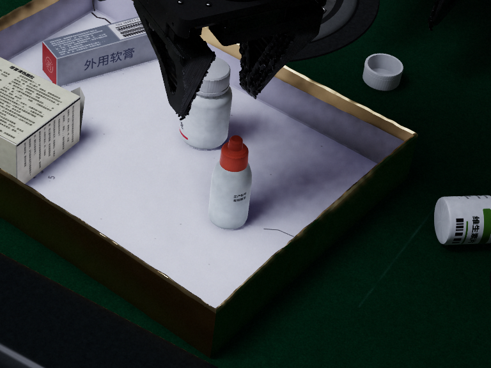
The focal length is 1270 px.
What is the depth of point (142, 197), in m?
0.88
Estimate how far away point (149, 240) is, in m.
0.85
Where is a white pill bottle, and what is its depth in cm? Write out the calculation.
Pixel: (476, 217)
Edges: (462, 196), (462, 244)
Size in pixels = 244 - 196 = 48 px
Actual size ~ 3.3 cm
Depth = focal length * actual size / size in pixels = 1270 * 3.3 / 48 = 87.3 cm
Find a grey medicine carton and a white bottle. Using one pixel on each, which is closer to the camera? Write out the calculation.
Grey medicine carton: at (68, 63), depth ~ 95.5 cm
White bottle: at (232, 187), depth ~ 83.8 cm
Comparison: 83.8 < 95.5
Closer to the camera: white bottle
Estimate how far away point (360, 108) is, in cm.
92.1
